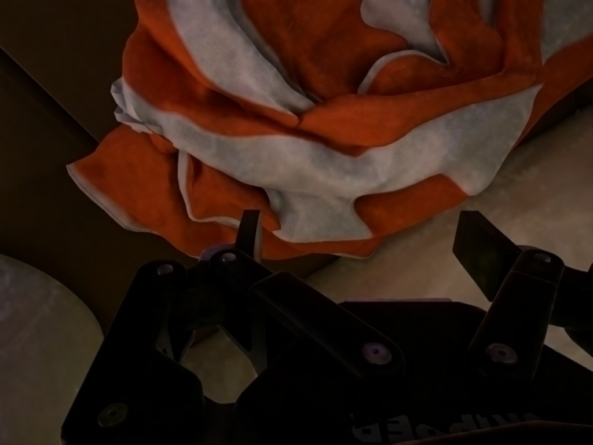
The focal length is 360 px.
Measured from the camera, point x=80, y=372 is 0.465 m away.
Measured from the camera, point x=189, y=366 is 0.589 m away.
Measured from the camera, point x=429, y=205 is 0.350 m away.
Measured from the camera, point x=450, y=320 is 0.090 m away.
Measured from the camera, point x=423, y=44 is 0.292 m away.
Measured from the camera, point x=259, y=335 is 0.097 m away.
